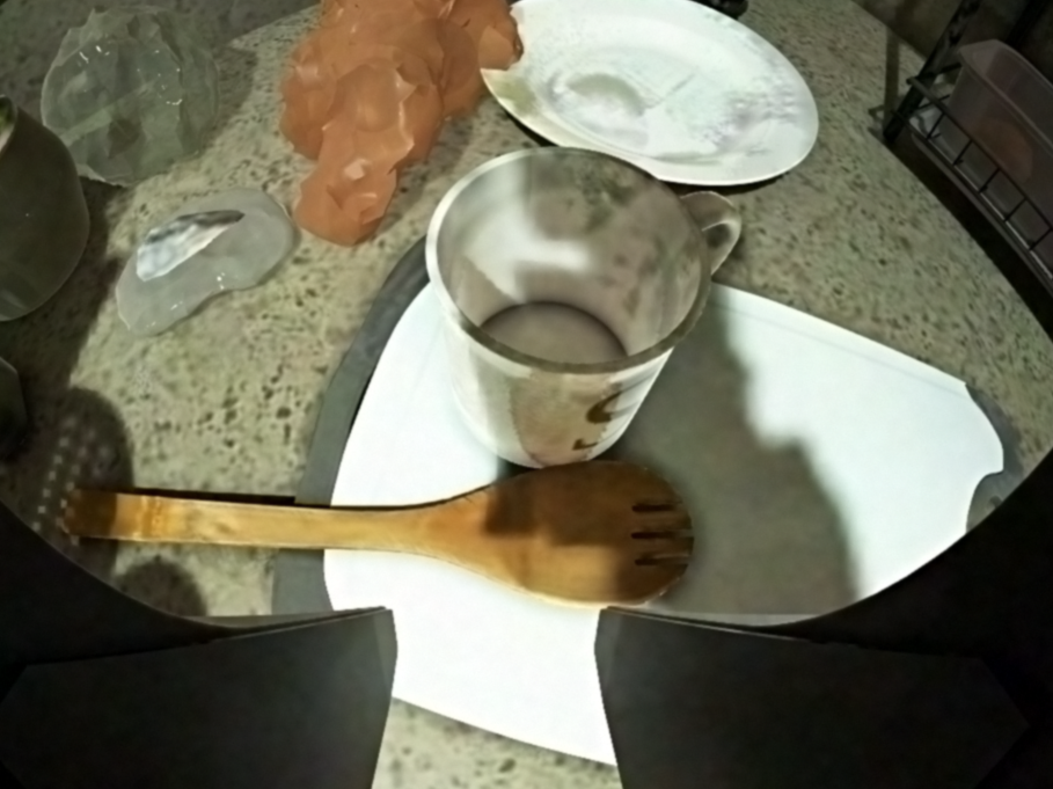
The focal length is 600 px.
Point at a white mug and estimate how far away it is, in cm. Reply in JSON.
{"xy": [546, 353], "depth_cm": 27.5}
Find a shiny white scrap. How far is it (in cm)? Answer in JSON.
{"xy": [174, 240], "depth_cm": 29.0}
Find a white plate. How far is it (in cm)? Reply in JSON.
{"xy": [686, 114], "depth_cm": 35.3}
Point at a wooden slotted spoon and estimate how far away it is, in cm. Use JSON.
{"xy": [571, 540], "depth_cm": 24.4}
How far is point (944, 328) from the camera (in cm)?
30.3
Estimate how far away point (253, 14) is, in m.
0.39
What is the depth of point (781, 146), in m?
0.31
